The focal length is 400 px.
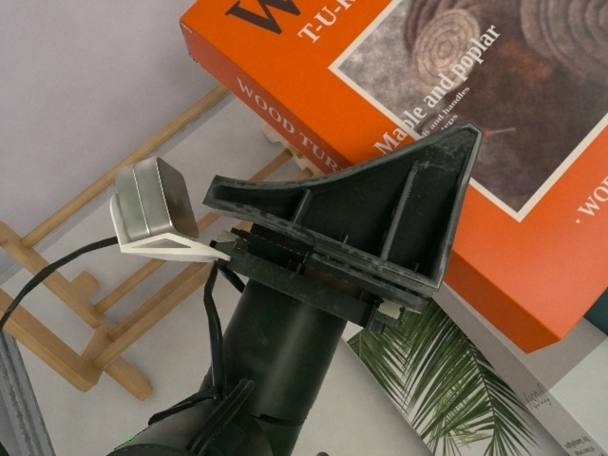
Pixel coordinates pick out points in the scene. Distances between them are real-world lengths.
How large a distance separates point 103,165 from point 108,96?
4.80 inches

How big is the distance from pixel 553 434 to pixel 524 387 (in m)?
0.04

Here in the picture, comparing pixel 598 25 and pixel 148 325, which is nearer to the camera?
pixel 598 25

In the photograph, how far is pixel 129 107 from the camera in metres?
0.61

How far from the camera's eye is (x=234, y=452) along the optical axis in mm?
135

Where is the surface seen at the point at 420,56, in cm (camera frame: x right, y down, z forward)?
(6.5, -9.5, 22.3)

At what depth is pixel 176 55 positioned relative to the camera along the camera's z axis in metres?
0.60

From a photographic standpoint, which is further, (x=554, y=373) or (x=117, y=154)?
(x=117, y=154)

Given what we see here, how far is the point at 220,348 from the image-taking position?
16.2 centimetres

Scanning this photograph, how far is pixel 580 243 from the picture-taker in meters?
0.20

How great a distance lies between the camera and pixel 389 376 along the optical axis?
405mm

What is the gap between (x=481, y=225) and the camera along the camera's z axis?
0.681 ft

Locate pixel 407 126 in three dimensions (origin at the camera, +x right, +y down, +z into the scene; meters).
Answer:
(0.056, -0.055, 0.218)

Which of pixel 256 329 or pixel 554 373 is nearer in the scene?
pixel 256 329

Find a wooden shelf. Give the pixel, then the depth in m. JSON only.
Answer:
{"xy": [106, 345], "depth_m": 0.481}

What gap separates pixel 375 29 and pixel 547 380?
296 mm

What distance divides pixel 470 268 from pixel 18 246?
501mm

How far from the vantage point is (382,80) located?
0.22 m
